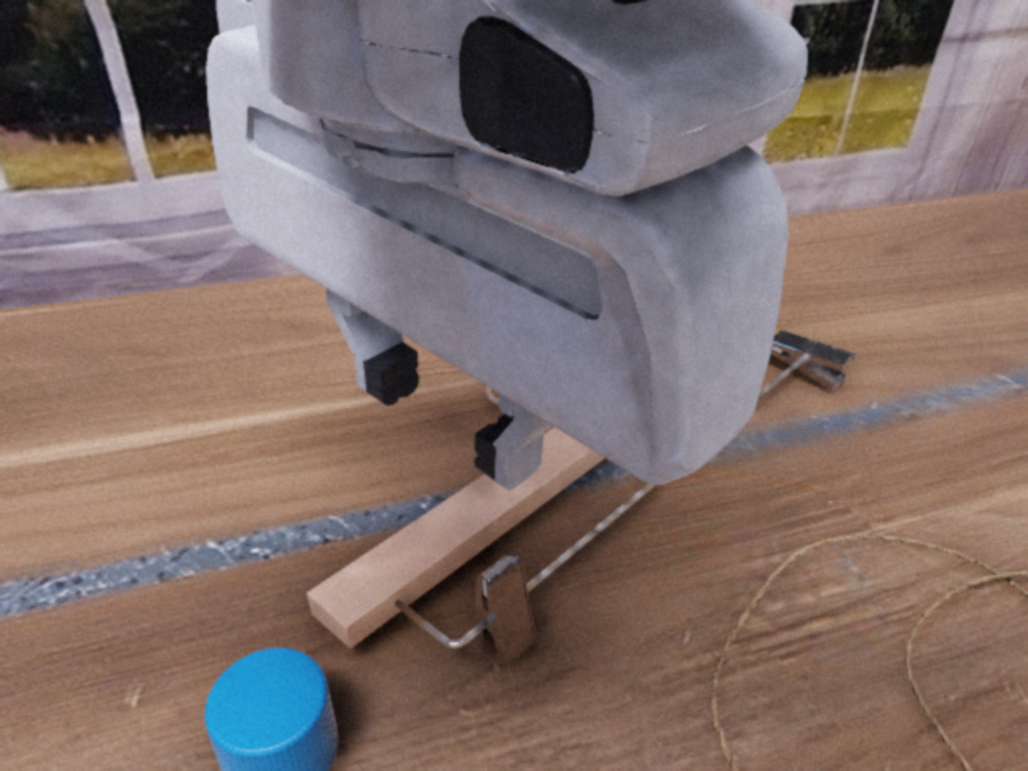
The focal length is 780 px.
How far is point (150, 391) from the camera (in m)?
0.459
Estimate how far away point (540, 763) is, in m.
0.287
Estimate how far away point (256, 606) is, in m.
0.339
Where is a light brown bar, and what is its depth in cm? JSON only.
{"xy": [481, 513], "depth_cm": 35.9}
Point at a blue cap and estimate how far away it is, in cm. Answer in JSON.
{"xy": [293, 705], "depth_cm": 26.6}
